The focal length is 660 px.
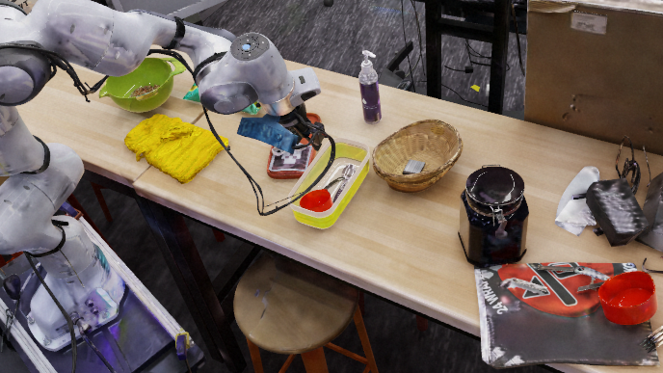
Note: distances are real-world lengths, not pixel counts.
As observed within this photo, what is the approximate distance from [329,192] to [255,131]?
245 millimetres

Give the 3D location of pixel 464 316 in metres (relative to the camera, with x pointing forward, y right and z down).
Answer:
(1.287, 0.256, 0.252)

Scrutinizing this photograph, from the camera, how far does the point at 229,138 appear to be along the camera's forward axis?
5.745 feet

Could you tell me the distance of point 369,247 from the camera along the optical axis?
1435 millimetres

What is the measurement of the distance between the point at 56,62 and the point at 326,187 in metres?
0.676

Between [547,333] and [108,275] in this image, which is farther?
[108,275]

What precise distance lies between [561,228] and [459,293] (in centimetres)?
27.3

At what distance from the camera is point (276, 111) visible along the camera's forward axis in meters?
1.330

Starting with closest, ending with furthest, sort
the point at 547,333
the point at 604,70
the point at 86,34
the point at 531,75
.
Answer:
the point at 86,34, the point at 547,333, the point at 604,70, the point at 531,75

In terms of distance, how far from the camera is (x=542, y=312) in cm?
126.6

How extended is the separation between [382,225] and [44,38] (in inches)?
30.82

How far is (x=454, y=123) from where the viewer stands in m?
1.677

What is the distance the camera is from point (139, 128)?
180.3 cm

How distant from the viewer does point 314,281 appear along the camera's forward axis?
1.783 meters

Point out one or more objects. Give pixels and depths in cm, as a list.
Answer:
- brown woven basket (399,146): 157.7 cm
- large dark jar (483,199): 125.3 cm
- wooden stool (267,311): 173.4 cm
- purple pump bottle (373,110): 167.5 cm

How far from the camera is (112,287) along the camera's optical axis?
4.853 feet

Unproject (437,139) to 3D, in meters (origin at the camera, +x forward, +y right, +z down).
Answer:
(1.589, 0.255, -0.113)

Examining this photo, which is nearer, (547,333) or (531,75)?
(547,333)
